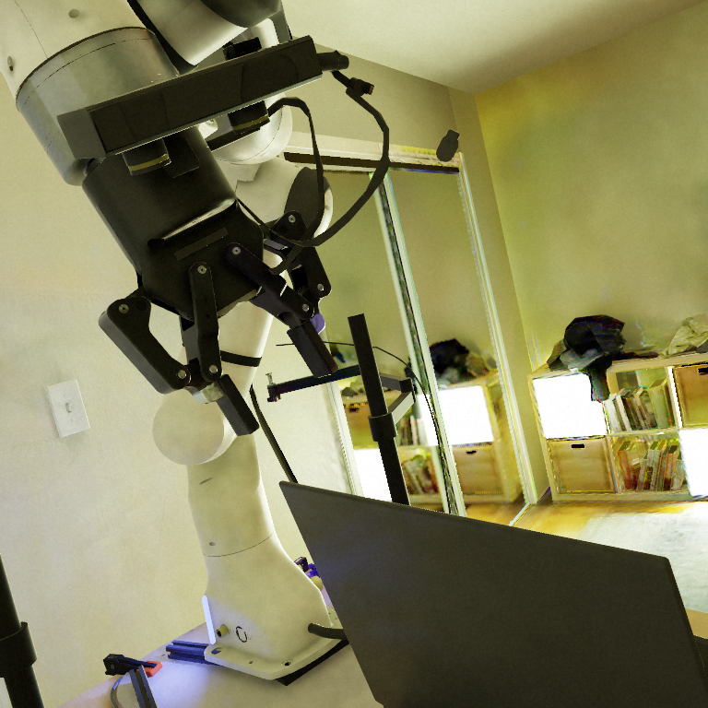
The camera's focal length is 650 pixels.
(1) How far into the scene is point <309, 67>, counting from the camera?
Solution: 0.34 m.
(2) Is it point <461, 642> or point <41, 671> that's closer to the camera?
Solution: Point <461, 642>.
(3) I want to know how far point <339, 452> is from the camera.
Solution: 2.36 m.
(4) ok so point <375, 438> and the white light switch near <60, 402>, which one is further away from the camera in this shot
Solution: The white light switch near <60, 402>.
